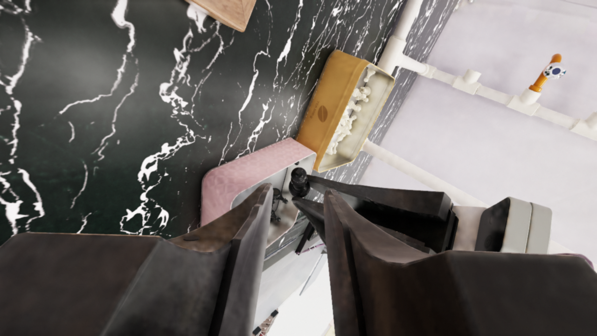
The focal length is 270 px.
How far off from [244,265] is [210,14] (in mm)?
198

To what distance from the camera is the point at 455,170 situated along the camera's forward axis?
89.7 centimetres

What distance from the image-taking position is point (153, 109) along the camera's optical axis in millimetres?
220

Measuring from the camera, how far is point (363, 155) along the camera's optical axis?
2.833ft

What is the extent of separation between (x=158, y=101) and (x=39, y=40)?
79mm

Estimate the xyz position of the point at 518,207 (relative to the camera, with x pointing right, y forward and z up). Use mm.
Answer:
(139, 169, -25)

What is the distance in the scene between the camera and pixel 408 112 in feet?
3.085

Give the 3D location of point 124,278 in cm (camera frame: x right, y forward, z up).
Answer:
(-2.0, 3.1, -1.3)

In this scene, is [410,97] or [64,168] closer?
[64,168]

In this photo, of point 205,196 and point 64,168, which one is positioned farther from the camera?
point 205,196

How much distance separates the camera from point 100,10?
6.33 inches

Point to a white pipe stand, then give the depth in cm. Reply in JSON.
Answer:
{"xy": [587, 127], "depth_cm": 65.5}

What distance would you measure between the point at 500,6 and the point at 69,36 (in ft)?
3.458

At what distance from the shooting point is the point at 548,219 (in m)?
0.164

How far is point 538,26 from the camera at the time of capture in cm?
75.9

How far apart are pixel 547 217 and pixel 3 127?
1.073 feet

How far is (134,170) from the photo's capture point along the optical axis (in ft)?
0.770

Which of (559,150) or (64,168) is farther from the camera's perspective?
(559,150)
